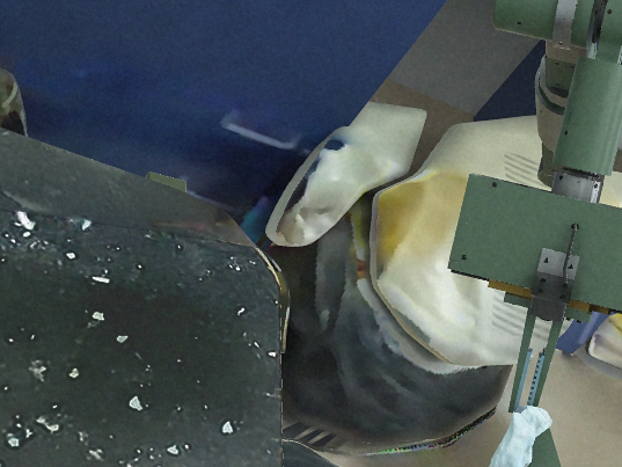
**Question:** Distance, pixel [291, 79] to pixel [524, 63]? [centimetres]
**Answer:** 86 cm.

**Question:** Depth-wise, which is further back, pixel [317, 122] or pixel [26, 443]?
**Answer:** Pixel [317, 122].

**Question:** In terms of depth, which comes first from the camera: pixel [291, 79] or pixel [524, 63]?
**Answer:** Pixel [291, 79].

